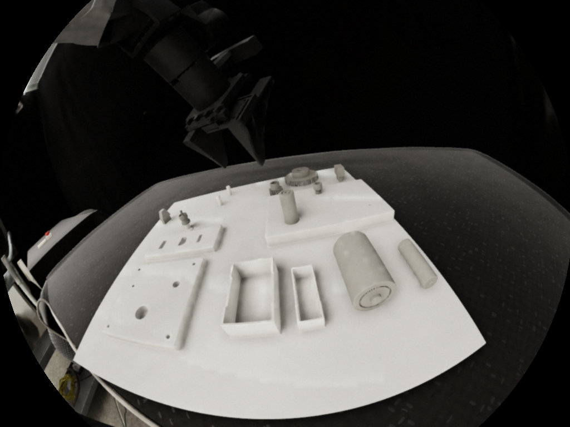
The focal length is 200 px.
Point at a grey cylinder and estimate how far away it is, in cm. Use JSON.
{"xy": [287, 195], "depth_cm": 20.4}
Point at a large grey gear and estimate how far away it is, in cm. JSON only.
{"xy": [298, 178], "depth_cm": 35.1}
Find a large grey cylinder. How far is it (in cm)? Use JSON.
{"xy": [358, 257], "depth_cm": 13.3}
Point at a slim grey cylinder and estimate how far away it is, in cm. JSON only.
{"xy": [414, 260], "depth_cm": 13.8}
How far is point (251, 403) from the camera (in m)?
0.081
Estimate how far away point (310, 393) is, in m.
0.083
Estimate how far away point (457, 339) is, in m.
0.079
